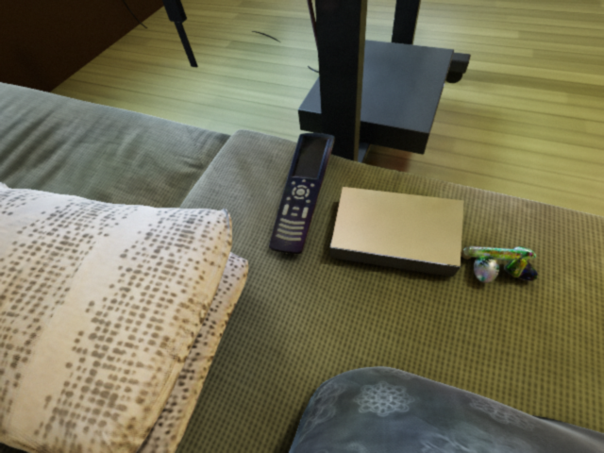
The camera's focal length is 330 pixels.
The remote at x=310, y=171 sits 53.4 cm from the camera.
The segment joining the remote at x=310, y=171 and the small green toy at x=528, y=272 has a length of 33.2 cm.
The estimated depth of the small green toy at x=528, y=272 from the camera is 41.4 cm.
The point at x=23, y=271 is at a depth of 32.5 cm.
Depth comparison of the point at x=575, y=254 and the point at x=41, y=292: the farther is the point at x=575, y=254.
